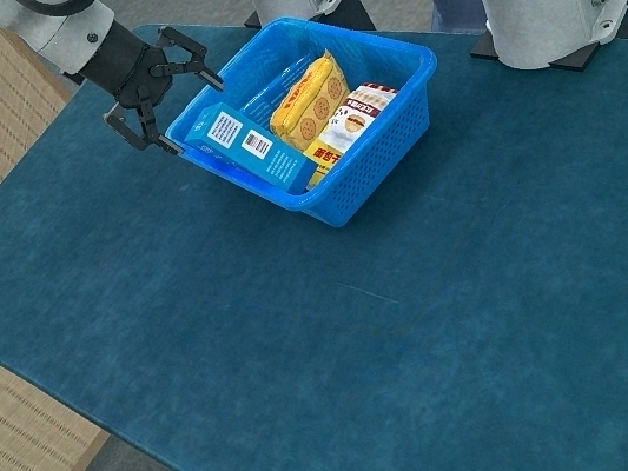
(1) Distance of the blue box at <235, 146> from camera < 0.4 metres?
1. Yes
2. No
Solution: 2
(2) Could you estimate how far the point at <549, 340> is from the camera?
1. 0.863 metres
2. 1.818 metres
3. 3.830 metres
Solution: 1
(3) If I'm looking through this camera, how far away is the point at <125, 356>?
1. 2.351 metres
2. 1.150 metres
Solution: 2
